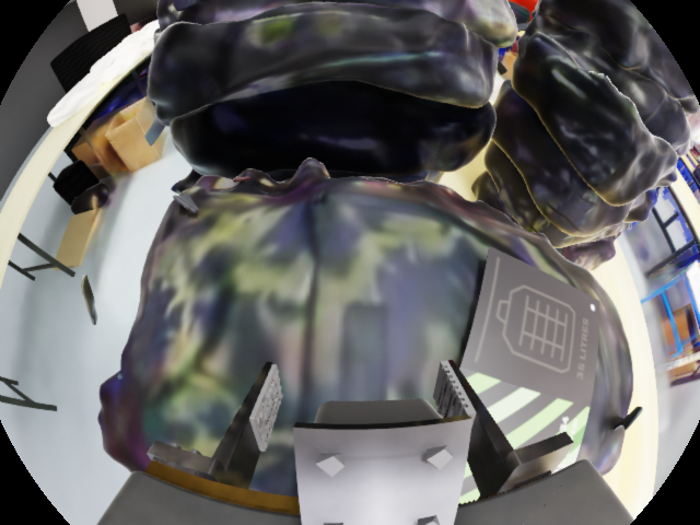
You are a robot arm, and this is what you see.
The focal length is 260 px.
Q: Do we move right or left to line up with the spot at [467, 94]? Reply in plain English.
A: That's right.
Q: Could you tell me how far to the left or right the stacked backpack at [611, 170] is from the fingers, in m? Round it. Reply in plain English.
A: About 0.38 m right.
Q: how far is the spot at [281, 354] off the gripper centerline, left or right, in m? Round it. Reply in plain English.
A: Maybe 0.05 m left.
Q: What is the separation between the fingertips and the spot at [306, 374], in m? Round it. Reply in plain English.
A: 0.05 m in a straight line.
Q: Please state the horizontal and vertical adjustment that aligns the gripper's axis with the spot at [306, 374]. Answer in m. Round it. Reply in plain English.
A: The gripper should go 0.03 m left and 0.02 m down.
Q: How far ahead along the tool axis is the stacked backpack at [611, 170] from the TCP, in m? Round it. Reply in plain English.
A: The stacked backpack at [611, 170] is 0.16 m ahead.
